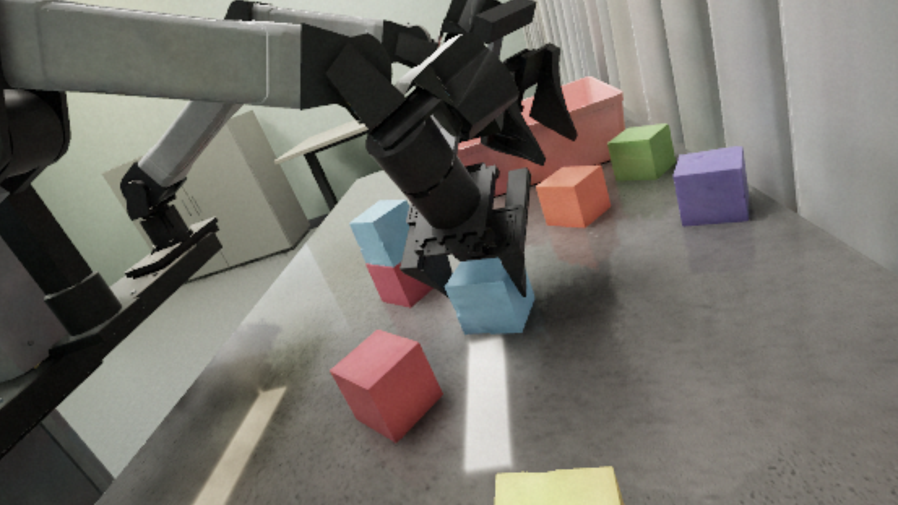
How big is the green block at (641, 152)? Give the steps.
Actual size ≈ 8.1 cm
Edges: (637, 126), (646, 180)
Size in pixels = sqrt((646 - 637)^2 + (180 - 126)^2) = 55 px
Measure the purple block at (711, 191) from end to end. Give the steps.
Actual size ≈ 8.1 cm
Edges: (706, 151), (716, 223)
Size in pixels = sqrt((716 - 706)^2 + (223 - 151)^2) = 73 px
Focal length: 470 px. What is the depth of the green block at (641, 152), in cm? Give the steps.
Distance from the camera = focal length * actual size / size in pixels = 470 * 8.1 / 55 = 69.2 cm
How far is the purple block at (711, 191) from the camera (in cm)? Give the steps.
Distance from the camera = focal length * actual size / size in pixels = 470 * 8.1 / 73 = 52.2 cm
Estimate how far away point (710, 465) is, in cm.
27.5
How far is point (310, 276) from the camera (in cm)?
81.4
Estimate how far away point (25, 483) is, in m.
0.665
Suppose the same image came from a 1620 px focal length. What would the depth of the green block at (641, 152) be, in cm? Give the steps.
Distance from the camera = focal length * actual size / size in pixels = 1620 * 8.1 / 55 = 238.6 cm
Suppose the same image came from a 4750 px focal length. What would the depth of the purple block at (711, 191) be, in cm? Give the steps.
Distance from the camera = focal length * actual size / size in pixels = 4750 * 8.1 / 73 = 527.1 cm
